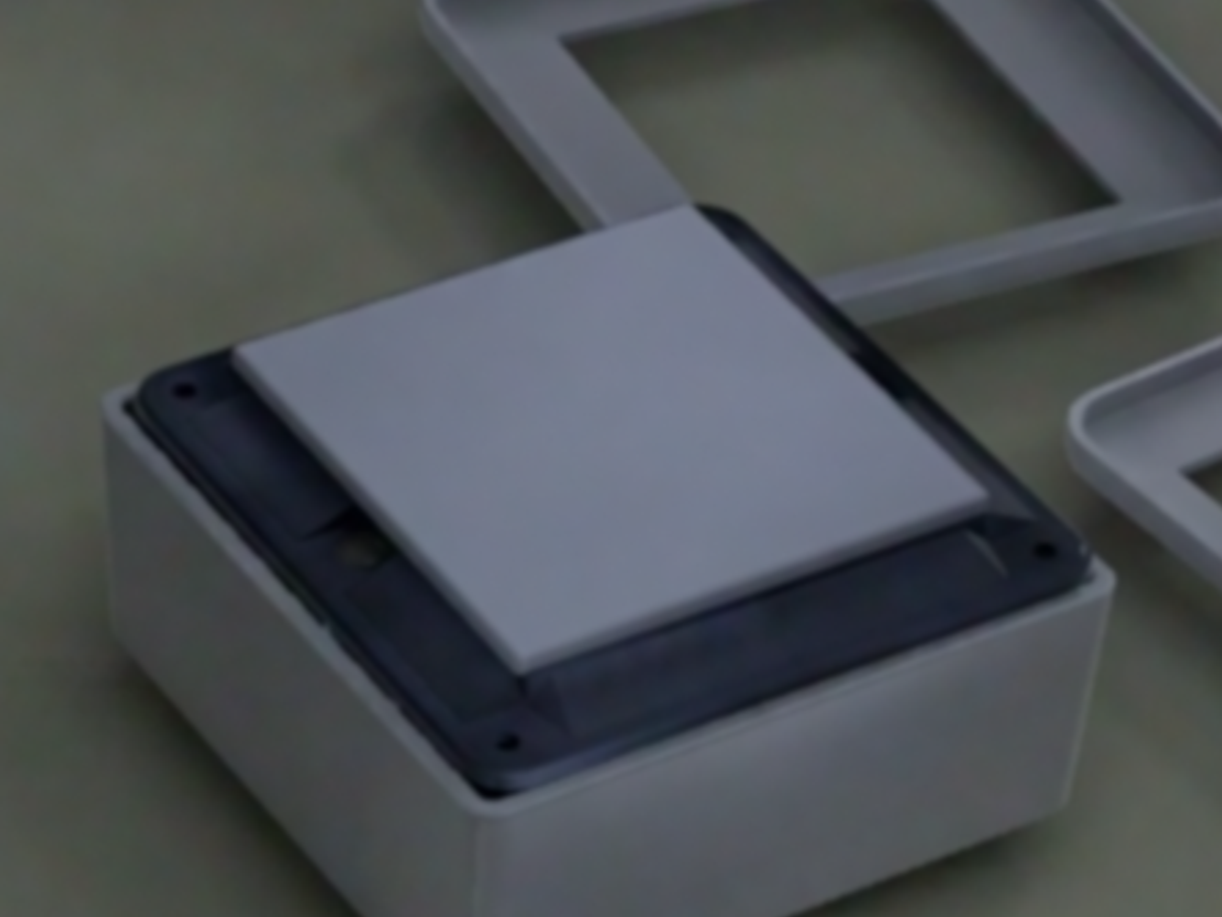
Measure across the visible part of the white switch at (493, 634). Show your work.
Actual size ≈ 9.5 cm
Edges: (212, 743), (985, 444)
Size in pixels = √((985 - 212)² + (743 - 444)²) = 829 px
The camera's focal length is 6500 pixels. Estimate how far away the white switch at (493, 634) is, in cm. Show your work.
Distance = focal length · actual size / size in pixels = 6500 · 9.5 / 829 = 74.5 cm
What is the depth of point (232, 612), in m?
0.73
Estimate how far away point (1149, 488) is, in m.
0.80
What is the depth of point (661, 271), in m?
0.76
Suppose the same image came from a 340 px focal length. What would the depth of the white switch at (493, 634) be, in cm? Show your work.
Distance = focal length · actual size / size in pixels = 340 · 9.5 / 829 = 3.9 cm
